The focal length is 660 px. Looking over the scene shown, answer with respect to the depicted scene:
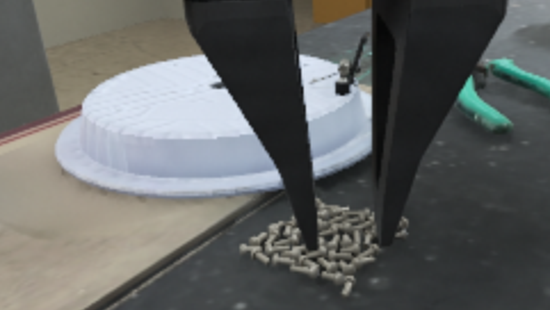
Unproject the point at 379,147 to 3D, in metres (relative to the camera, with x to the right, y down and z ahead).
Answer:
(0.029, -0.002, 0.182)

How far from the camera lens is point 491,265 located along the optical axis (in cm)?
23.0

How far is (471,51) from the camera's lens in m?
0.135

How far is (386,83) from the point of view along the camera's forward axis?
0.596 ft

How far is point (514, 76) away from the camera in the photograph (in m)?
0.394

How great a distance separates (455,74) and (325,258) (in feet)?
0.395

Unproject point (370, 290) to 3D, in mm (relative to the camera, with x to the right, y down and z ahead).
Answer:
(33, 47, 222)

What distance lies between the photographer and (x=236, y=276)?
23.7cm

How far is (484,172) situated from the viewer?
0.302m

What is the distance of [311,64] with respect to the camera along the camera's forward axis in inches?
15.17

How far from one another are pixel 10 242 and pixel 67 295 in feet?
0.169

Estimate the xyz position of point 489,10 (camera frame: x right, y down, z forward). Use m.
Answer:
(0.042, -0.028, 0.128)

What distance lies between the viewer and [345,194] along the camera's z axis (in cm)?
29.2

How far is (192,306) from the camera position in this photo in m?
0.222
